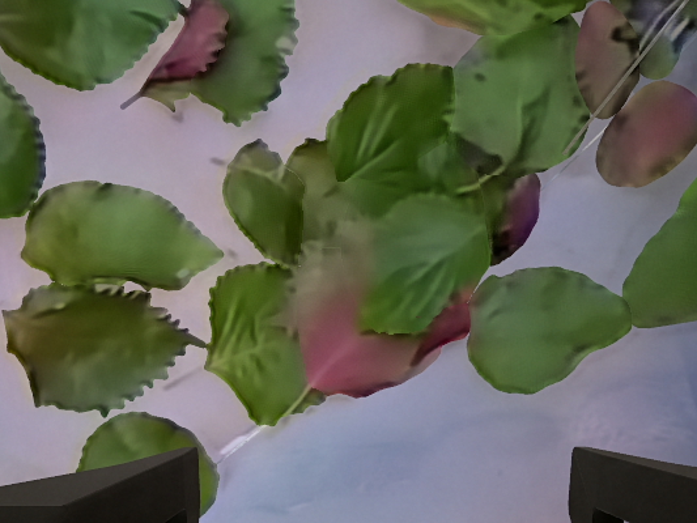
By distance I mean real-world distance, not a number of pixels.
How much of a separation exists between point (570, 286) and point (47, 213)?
22.1cm

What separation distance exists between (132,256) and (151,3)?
122mm

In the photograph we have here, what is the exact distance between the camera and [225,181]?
384 millimetres

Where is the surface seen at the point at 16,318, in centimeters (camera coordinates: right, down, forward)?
(-14.0, 2.4, 35.7)

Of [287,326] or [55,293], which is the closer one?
[55,293]

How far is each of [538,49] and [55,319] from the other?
0.817ft

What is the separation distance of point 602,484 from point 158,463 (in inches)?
3.00

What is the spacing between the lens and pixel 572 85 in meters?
0.397

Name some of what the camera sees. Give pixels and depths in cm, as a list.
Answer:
- toothed olive leaf (132,344): 37.7 cm

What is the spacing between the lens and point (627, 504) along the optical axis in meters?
0.139

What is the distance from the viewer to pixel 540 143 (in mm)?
387

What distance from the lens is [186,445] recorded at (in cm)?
37.9

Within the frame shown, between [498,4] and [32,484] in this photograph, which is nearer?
[32,484]

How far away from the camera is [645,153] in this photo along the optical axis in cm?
36.0

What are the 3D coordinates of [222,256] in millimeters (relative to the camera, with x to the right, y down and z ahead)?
(-57, -2, 387)

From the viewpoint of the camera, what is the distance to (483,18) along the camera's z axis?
402mm

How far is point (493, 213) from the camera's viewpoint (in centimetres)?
38.8

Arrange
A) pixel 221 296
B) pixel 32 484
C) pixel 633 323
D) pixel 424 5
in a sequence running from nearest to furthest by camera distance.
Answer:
1. pixel 32 484
2. pixel 633 323
3. pixel 221 296
4. pixel 424 5
